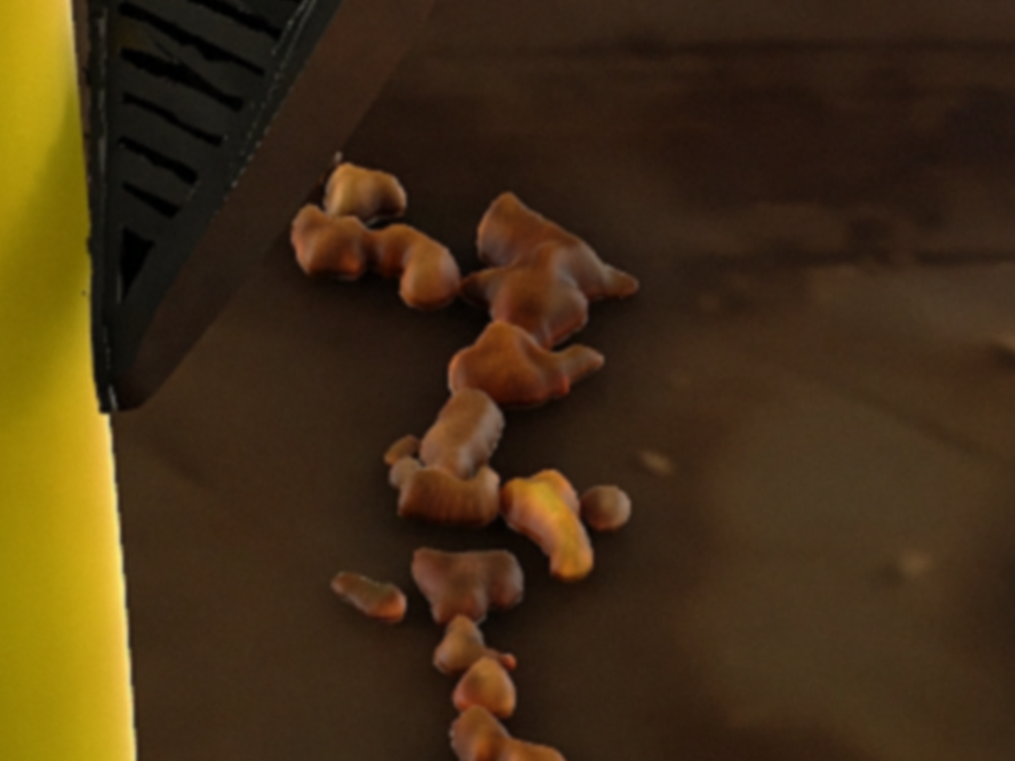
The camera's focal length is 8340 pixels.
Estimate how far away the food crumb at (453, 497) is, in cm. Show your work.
Physical size ~ 1.1 cm
Edge pixels: (397, 497), (498, 497)
Size in pixels = 498 - 397 = 101 px
Distance from the camera = focal length * physical size / size in pixels = 8340 * 1.1 / 101 = 90.8 cm
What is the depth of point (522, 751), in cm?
90.5
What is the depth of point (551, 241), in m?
0.977
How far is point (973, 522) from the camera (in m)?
0.951
